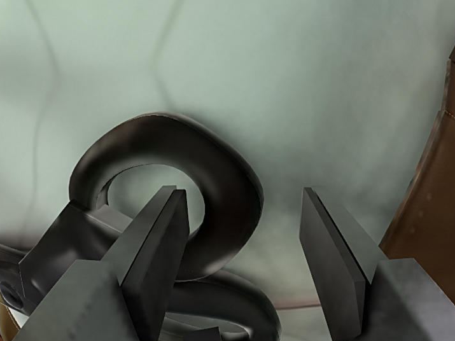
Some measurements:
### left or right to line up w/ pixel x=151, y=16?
left

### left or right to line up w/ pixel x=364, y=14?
right

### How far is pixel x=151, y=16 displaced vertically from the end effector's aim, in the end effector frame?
6.0 cm up

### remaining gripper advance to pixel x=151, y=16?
1.8 cm

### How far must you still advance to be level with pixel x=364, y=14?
0.7 cm

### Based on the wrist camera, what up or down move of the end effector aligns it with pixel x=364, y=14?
5.9 cm up

